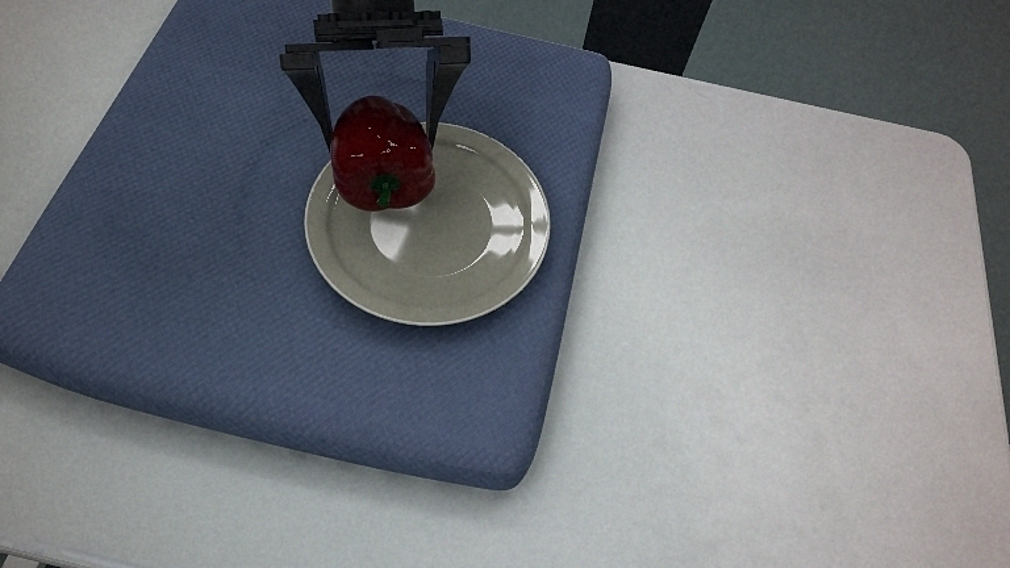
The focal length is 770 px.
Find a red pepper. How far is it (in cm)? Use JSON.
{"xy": [396, 174], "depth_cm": 56.1}
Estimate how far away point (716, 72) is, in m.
1.832
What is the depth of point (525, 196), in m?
0.636
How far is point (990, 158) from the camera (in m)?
1.777
